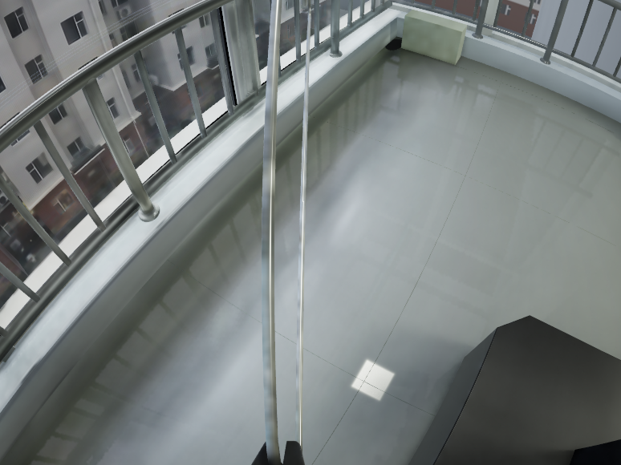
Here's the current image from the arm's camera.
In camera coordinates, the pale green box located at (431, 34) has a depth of 1.639 m.
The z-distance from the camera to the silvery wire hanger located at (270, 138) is 0.077 m.
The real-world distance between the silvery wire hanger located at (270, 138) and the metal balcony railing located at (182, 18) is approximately 0.892 m.
